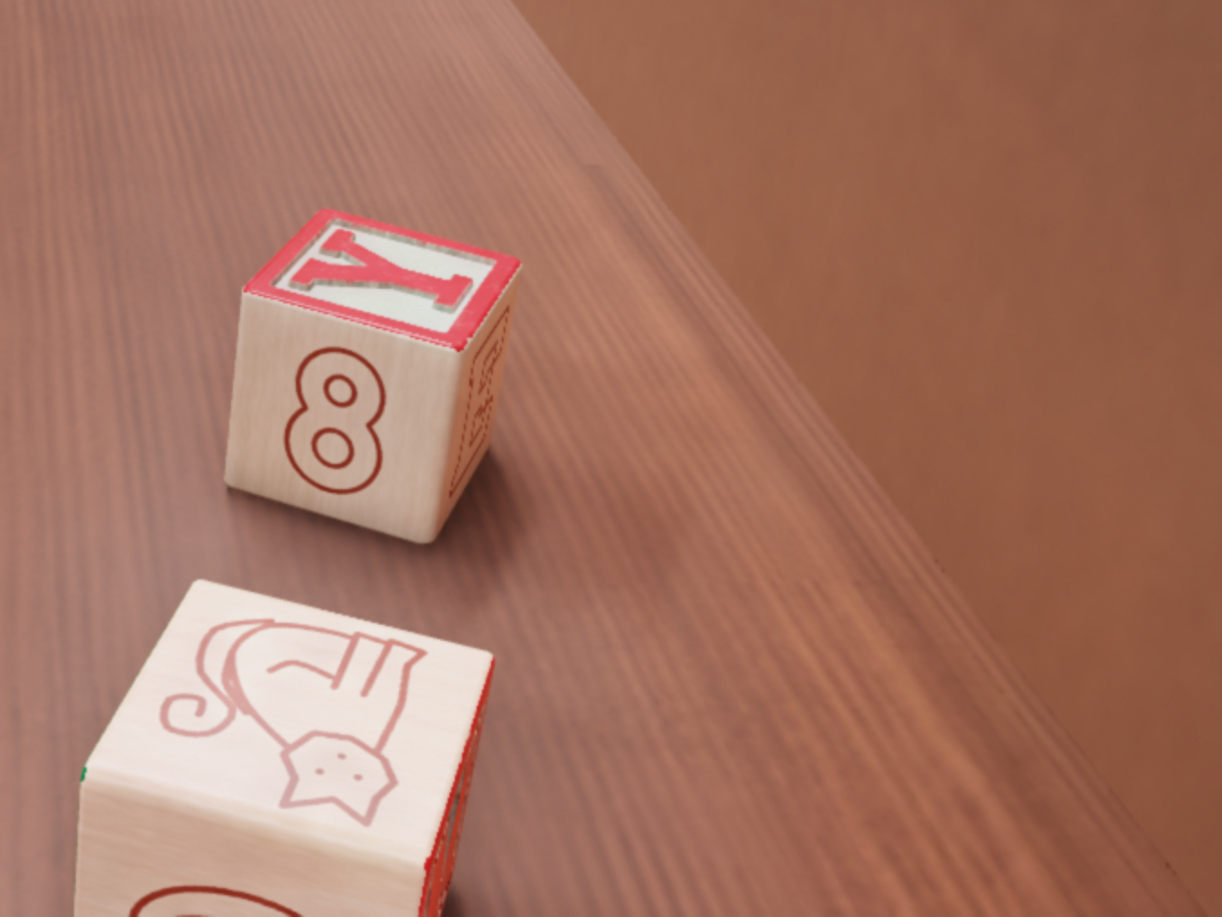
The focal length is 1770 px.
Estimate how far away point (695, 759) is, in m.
0.202
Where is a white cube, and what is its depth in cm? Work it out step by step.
Pixel: (327, 389)
Endpoints: (327, 516), (402, 227)
Size in the image = sqrt((402 - 327)^2 + (516 - 227)^2) = 299 px
Real size ≈ 4.1 cm
Depth = focal length * real size / size in the image = 1770 * 4.1 / 299 = 24.3 cm
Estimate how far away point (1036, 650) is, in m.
0.221
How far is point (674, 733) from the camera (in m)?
0.205
